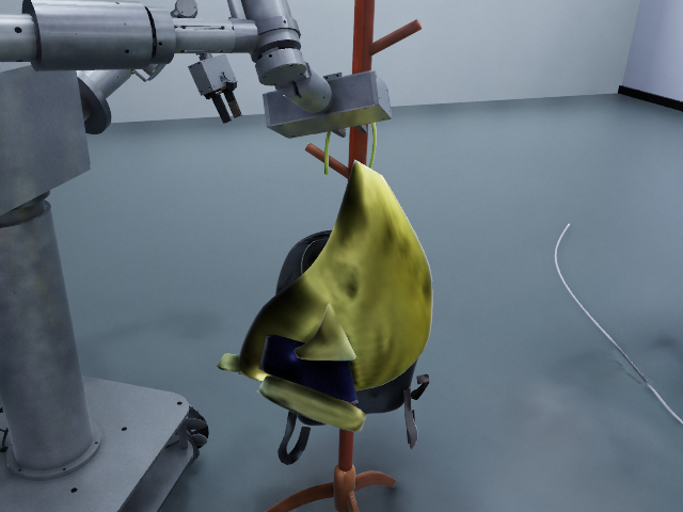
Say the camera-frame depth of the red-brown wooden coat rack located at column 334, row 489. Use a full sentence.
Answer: The depth of the red-brown wooden coat rack located at column 334, row 489 is 1.44 m.
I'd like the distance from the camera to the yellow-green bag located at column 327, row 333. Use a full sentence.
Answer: The image puts the yellow-green bag located at column 327, row 333 at a depth of 1.05 m.
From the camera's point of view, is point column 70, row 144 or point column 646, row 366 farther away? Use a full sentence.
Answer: Measured from the camera, the farther of point column 646, row 366 and point column 70, row 144 is point column 646, row 366.
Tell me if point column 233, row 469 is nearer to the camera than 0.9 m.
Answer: No.
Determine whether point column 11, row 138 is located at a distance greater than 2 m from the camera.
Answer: No.
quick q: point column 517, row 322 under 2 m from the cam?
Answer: No.
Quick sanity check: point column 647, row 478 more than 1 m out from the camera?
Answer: Yes.
